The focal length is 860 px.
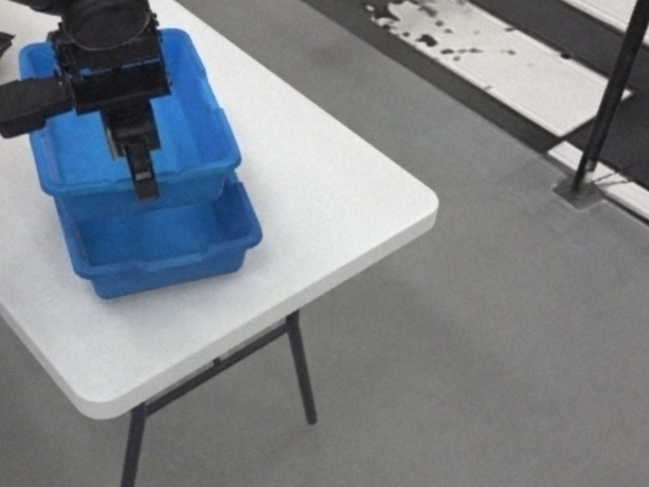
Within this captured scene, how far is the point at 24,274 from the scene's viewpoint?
1105mm

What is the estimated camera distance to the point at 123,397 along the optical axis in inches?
39.08

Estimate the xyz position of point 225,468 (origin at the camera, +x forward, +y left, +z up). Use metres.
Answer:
(1.775, 0.204, -0.463)

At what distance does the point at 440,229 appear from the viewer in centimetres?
233.4

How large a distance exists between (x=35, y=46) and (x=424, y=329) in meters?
1.215

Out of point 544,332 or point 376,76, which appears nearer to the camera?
point 544,332

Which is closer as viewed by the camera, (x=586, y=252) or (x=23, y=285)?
(x=23, y=285)

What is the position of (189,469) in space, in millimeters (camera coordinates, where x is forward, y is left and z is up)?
(1766, 278, -464)

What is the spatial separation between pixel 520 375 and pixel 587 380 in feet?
0.515

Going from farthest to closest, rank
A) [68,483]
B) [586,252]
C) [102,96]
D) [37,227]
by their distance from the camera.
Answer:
[586,252] > [68,483] > [37,227] > [102,96]

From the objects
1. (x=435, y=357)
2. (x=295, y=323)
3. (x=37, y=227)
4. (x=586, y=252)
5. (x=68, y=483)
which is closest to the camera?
(x=37, y=227)

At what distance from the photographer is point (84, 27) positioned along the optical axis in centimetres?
68.2

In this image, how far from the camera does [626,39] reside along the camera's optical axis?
2109mm

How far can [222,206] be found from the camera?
1.190 metres

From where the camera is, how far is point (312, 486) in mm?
1762

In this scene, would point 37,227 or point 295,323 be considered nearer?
point 37,227

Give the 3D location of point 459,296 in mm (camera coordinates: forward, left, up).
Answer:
(2166, -340, -133)

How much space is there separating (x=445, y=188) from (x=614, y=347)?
2.155ft

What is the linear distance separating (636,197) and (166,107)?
1.706 metres

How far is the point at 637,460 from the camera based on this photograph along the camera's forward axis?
1.869 m

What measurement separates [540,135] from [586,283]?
0.619 meters

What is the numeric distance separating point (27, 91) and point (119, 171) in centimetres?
29.1

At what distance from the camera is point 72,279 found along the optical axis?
3.627 feet
